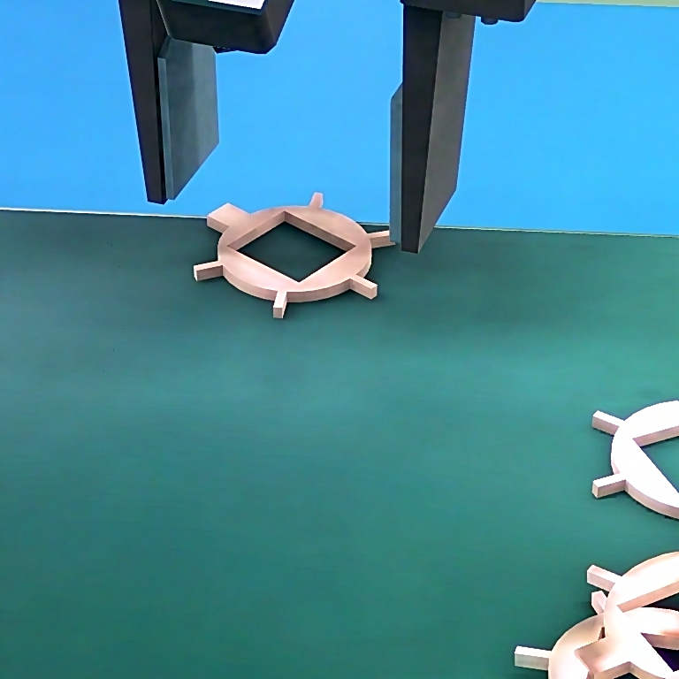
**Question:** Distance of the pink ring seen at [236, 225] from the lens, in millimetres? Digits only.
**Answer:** 539

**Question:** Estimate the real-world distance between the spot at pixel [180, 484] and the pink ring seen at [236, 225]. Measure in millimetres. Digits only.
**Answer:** 95

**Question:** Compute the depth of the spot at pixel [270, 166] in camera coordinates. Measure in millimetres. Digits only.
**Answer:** 2028

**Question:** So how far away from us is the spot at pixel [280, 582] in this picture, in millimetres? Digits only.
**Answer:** 440

